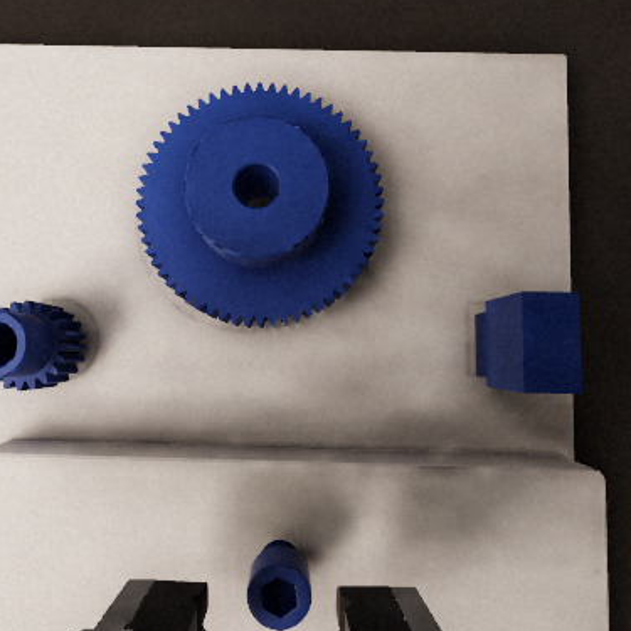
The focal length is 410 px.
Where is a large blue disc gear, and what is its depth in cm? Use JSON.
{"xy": [254, 248], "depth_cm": 9.4}
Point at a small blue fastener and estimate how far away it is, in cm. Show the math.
Position in the image: (273, 583)
Edges: (247, 585), (310, 585)
Size in pixels = 310 - 247 = 63 px
Real size ≈ 1.2 cm
Distance from the camera = focal length * real size / size in pixels = 410 * 1.2 / 63 = 7.8 cm
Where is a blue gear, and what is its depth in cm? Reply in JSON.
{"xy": [26, 354], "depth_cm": 9.2}
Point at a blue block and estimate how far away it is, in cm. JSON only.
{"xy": [535, 360], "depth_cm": 8.6}
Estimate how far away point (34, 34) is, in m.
0.126
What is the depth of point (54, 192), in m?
0.116
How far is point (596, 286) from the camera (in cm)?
11.9
